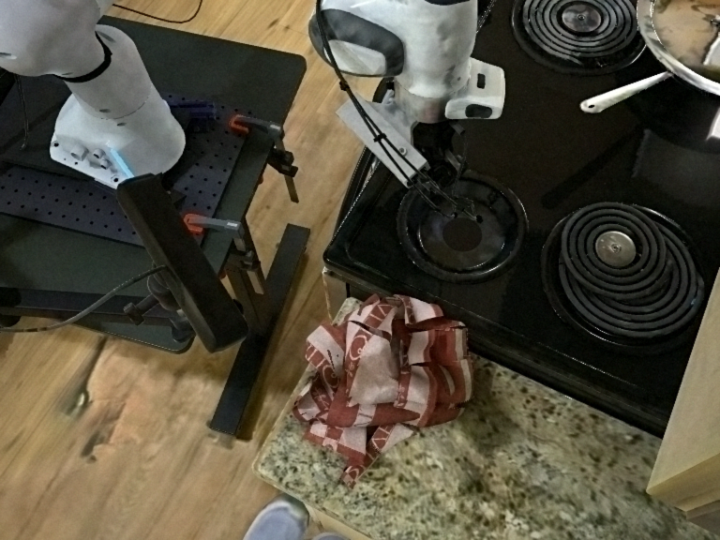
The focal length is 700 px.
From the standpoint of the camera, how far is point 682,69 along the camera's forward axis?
103.0 cm

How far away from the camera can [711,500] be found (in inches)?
11.29

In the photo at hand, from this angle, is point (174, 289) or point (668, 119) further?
point (668, 119)

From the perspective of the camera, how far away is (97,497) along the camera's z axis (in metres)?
1.717

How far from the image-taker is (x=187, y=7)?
2466 millimetres

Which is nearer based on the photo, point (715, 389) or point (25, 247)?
point (715, 389)

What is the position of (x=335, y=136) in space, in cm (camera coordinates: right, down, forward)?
(-7.8, -42.2, 220.0)

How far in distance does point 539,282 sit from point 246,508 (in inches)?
42.33

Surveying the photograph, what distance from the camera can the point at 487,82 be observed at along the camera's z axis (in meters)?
0.811

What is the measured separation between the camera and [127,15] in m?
2.452

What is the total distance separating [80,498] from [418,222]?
1.220 meters

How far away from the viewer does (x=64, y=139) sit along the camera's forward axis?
44.15 inches

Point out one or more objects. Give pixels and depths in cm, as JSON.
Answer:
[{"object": "burner", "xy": [621, 254], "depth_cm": 93.8}]

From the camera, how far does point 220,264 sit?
1.120m

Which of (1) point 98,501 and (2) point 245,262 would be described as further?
(1) point 98,501

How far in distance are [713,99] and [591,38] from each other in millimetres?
212

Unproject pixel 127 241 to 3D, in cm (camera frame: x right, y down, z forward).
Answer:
(-37.6, -4.6, 113.0)

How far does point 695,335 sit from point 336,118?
5.028 ft
